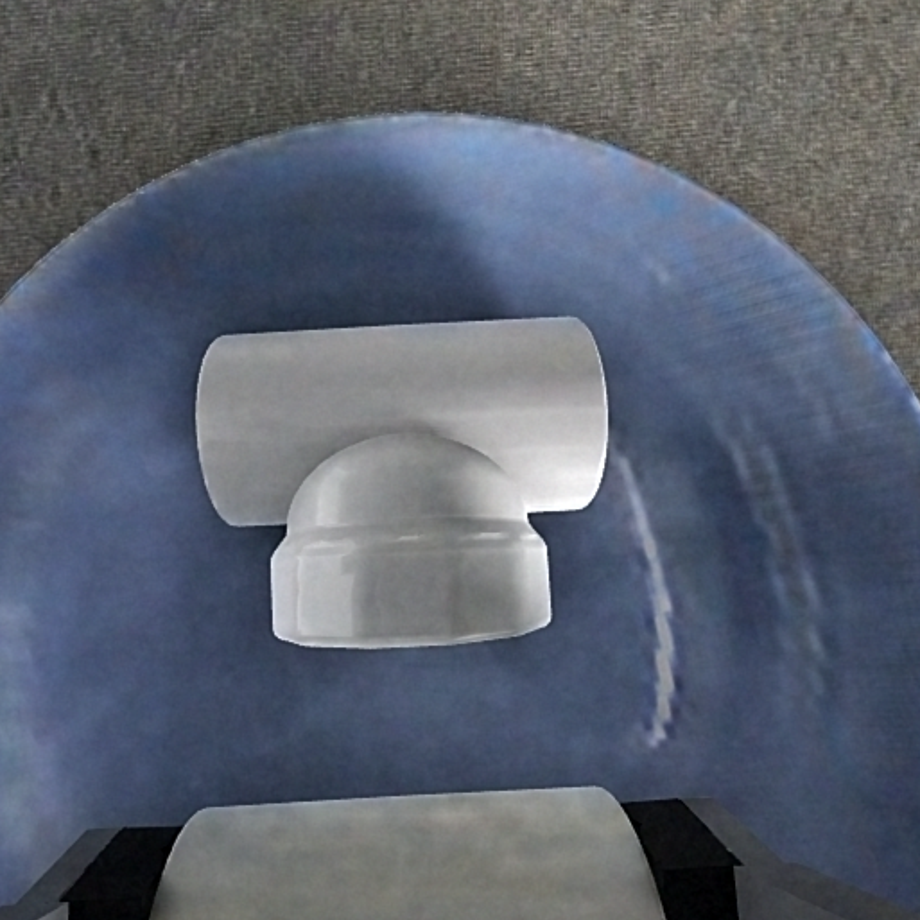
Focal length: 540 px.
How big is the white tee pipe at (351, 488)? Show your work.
True span ≈ 6.3 cm
Edges: (210, 495), (602, 476)
Apparent span = √((602 - 210)² + (495 - 476)²) = 392 px
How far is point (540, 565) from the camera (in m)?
0.085
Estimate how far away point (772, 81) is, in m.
0.130
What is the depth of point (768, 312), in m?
0.103
